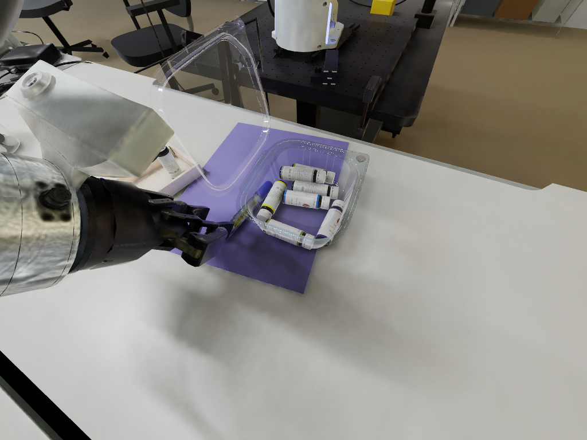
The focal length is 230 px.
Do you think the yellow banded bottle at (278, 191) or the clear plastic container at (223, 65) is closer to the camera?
The clear plastic container.
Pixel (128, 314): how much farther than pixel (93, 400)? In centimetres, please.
4.9 cm.
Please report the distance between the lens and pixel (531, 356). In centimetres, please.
25.8 cm.
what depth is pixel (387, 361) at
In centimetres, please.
26.0 cm.
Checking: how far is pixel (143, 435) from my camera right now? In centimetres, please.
23.2 cm.
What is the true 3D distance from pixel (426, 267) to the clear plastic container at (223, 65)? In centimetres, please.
37.4 cm.
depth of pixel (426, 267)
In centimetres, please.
32.0 cm.
